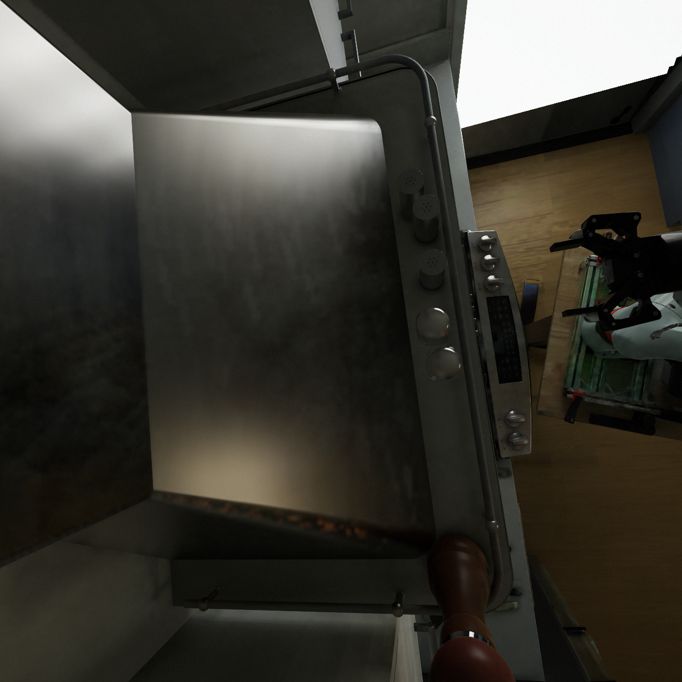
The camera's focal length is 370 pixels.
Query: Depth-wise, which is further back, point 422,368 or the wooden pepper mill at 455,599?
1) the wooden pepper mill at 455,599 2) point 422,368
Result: 2) point 422,368
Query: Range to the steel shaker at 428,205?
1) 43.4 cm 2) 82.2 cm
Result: 1) 43.4 cm
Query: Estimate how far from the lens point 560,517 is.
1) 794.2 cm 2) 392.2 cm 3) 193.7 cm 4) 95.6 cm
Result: 3) 193.7 cm
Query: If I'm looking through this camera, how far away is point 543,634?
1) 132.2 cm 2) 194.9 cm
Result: 1) 132.2 cm
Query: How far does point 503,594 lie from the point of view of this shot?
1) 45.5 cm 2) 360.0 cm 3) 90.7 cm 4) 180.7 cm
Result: 1) 45.5 cm
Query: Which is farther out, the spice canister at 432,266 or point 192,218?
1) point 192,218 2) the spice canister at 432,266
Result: 2) the spice canister at 432,266
